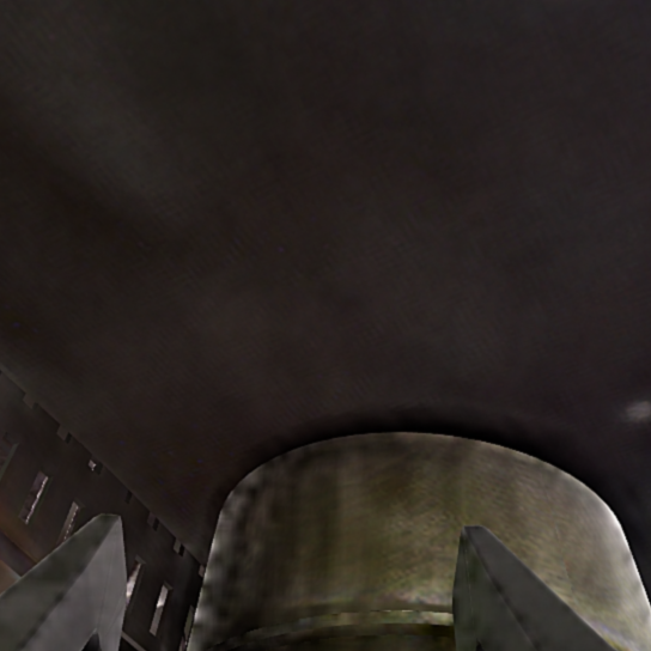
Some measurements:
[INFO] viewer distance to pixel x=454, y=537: 27 centimetres
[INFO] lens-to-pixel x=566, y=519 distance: 29 centimetres
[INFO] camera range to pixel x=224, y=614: 28 centimetres
